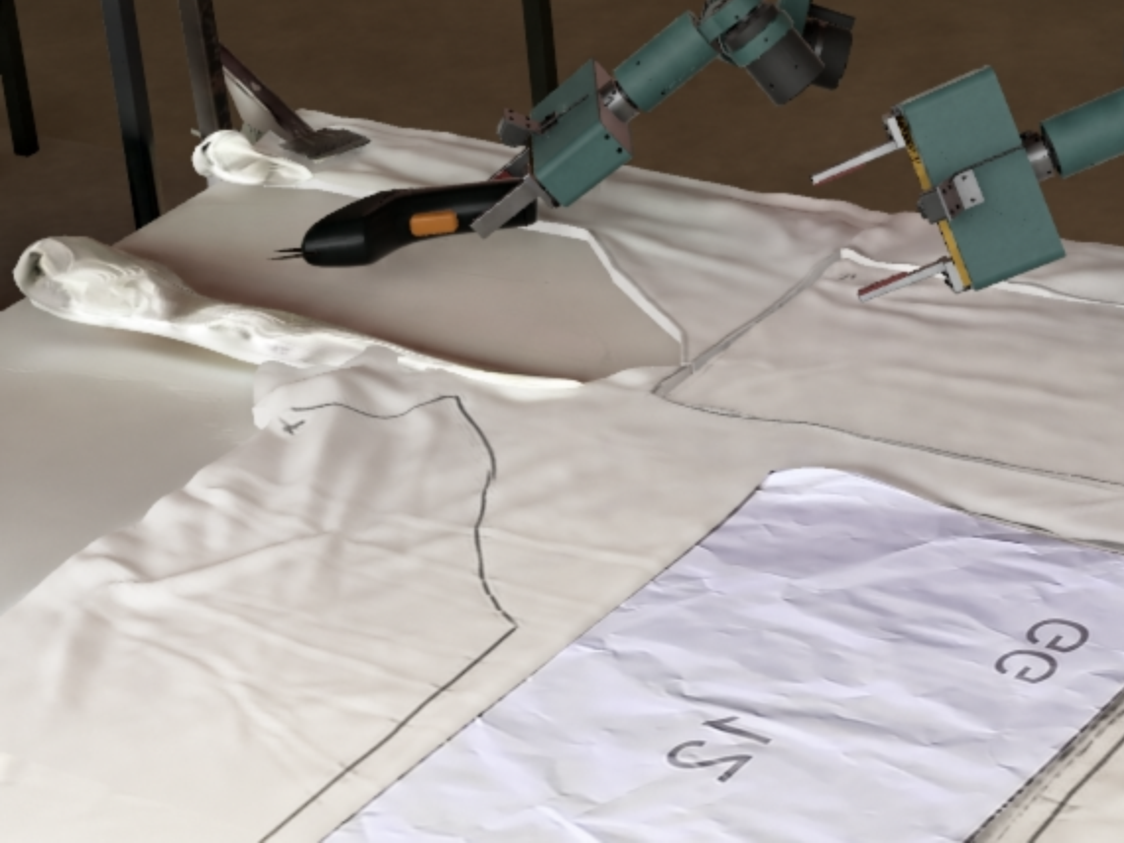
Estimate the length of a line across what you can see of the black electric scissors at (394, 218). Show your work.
Real span ~ 5.1 cm
Opposite edges: (386, 191), (403, 246)
Apparent span = sqrt((403 - 386)**2 + (246 - 191)**2) = 58 px
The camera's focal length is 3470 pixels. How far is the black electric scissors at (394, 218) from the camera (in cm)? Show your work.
Distance = focal length * real span / apparent span = 3470 * 5.1 / 58 = 305.1 cm
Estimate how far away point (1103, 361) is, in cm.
272.7
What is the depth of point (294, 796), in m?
2.247
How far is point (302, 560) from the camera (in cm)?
252.8
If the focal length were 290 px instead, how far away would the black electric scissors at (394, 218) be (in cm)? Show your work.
Distance = focal length * real span / apparent span = 290 * 5.1 / 58 = 25.5 cm
